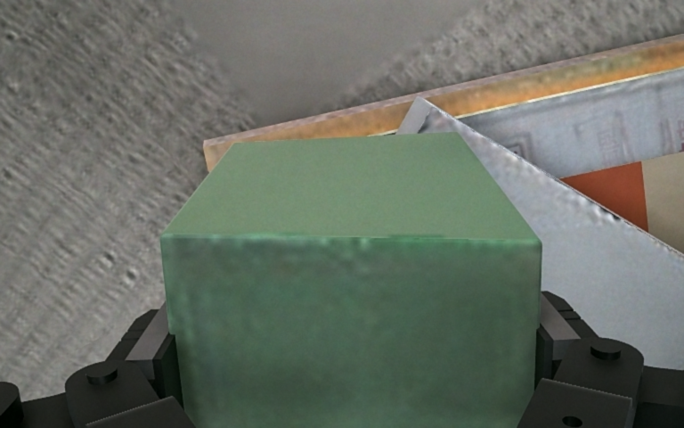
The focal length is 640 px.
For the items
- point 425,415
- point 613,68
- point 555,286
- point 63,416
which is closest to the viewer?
point 63,416

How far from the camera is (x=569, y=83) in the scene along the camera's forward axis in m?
0.240

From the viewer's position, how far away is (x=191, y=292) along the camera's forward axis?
0.399 ft

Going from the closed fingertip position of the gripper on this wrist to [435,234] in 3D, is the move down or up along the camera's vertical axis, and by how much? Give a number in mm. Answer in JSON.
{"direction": "up", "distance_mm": 21}

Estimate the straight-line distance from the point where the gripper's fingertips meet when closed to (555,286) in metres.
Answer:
0.096

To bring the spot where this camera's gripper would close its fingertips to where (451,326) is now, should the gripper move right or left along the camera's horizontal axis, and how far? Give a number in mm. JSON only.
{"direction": "right", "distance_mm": 19}

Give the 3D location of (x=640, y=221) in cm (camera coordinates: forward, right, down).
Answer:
(25.5, 12.0, 0.3)

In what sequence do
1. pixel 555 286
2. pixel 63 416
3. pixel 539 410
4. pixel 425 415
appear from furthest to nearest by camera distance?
1. pixel 555 286
2. pixel 425 415
3. pixel 63 416
4. pixel 539 410

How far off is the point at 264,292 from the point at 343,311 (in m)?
0.015

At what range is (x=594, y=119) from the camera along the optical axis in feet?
0.807

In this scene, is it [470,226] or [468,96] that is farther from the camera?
[468,96]

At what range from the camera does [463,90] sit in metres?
0.242

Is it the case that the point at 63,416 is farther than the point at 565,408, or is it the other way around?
the point at 63,416

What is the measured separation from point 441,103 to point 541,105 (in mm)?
39

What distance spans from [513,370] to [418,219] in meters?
0.034

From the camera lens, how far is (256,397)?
12.7 cm

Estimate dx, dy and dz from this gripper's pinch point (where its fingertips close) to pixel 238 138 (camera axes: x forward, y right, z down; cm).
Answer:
(9.2, -4.2, -5.4)

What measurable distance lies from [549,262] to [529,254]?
0.351 ft

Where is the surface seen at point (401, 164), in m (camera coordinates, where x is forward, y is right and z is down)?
(0.155, 0.014, -0.012)

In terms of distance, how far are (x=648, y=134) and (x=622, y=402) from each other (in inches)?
7.49

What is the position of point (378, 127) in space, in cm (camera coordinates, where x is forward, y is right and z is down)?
(24.4, 1.4, -3.3)

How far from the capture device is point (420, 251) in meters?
0.117

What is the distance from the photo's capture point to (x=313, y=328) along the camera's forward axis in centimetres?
12.2

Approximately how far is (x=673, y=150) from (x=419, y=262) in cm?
17.9

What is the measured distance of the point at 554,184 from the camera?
210 mm

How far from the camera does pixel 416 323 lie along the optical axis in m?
0.121
